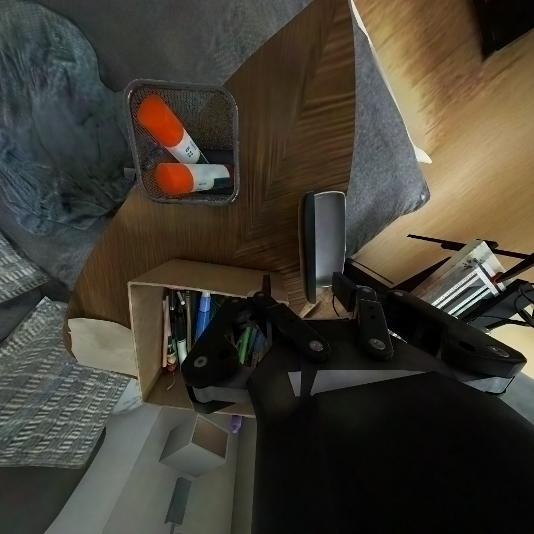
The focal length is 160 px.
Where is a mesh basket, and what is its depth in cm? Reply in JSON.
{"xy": [213, 158], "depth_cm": 24.6}
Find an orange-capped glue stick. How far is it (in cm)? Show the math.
Position in the image: (187, 153)
Edge pixels: (179, 161), (196, 145)
Size in pixels = √((196 − 179)² + (161 − 145)²) = 23 px
Real size ≈ 2.8 cm
Distance from the camera = focal length × real size ÷ size in pixels = 160 × 2.8 ÷ 23 = 19.5 cm
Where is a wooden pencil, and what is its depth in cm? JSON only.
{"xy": [166, 330], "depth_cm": 28.3}
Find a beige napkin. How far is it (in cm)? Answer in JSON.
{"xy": [111, 348], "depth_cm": 35.9}
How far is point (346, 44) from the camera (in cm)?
20.9
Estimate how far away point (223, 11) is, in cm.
50.4
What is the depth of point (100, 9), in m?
0.475
